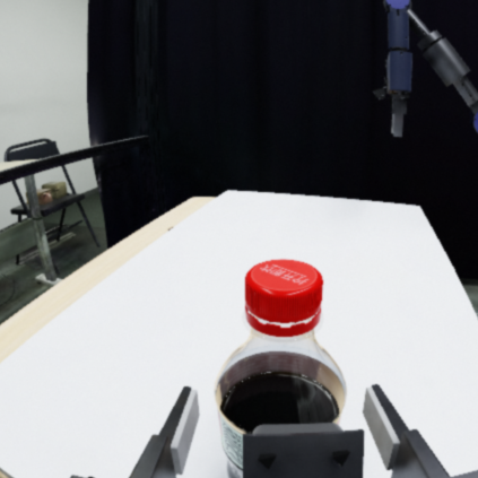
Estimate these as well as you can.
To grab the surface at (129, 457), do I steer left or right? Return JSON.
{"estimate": "left"}
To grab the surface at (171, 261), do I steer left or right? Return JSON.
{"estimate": "left"}
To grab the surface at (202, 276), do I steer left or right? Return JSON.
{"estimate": "left"}
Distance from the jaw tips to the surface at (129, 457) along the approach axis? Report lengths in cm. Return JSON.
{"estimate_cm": 2.5}
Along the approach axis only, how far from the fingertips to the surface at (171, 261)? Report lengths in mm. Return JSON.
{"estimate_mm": 343}
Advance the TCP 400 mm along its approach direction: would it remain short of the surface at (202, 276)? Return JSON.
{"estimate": false}
